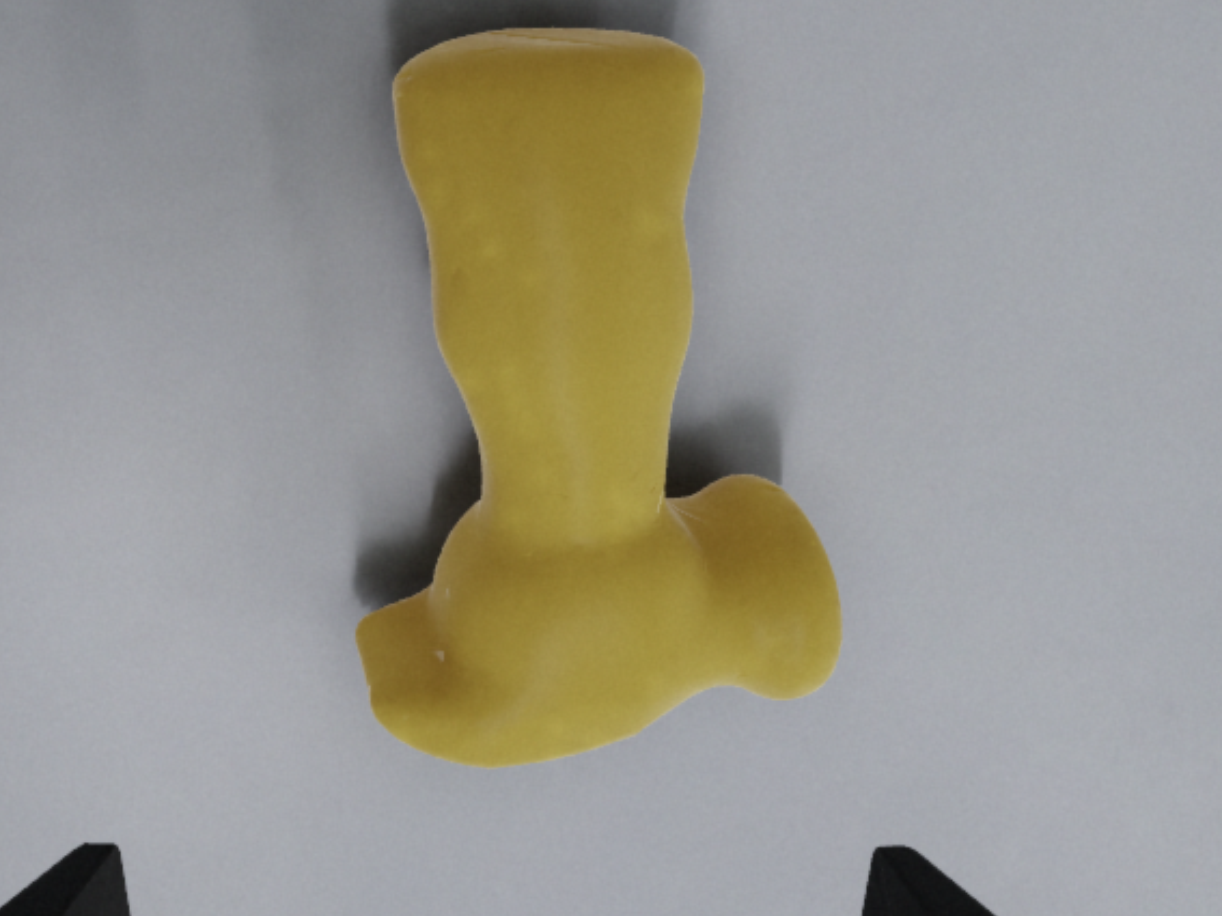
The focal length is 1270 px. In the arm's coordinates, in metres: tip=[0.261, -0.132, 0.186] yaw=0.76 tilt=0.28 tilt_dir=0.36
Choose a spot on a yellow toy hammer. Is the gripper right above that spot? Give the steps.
Yellow toy hammer: at (567, 634)
Where the gripper would land: (322, 338)
Error right in the picture ≈ 0.029 m
Error up in the picture ≈ -0.035 m
Picture right, in the arm's axes = (cos(yaw), sin(yaw)) = (cos(0.76), sin(0.76)) = (0.725, 0.689)
Picture up, in the arm's axes = (-sin(yaw), cos(yaw)) = (-0.689, 0.725)
Move = error right × picture right + error up × picture up = 0.029 × (0.725, 0.689) + (-0.035) × (-0.689, 0.725) = (0.045, -0.005) m
New position = tip + move = (0.261, -0.132) + (0.045, -0.005) = (0.306, -0.137) m
Length of the move = √(0.045² + (-0.005)²) = 0.045 m
Lined up (within 0.02 m)? 0.045 ≥ 0.02, so no
